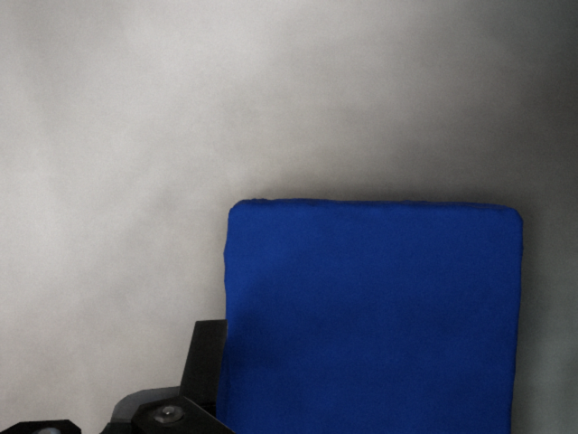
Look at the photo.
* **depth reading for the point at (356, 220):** 6.6 in
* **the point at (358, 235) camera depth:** 6.6 in
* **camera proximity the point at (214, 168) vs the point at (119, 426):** The point at (119, 426)
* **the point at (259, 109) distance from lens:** 7.3 in
